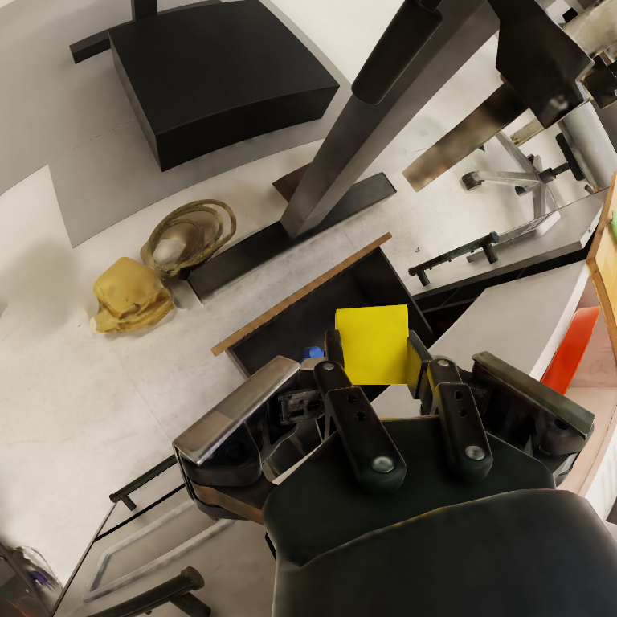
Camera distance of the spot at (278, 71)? 24.7 inches.
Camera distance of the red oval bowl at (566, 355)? 6.5 inches.
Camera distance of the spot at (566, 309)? 7.6 inches.
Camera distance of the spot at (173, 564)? 7.8 inches.
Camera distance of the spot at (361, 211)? 29.2 inches.
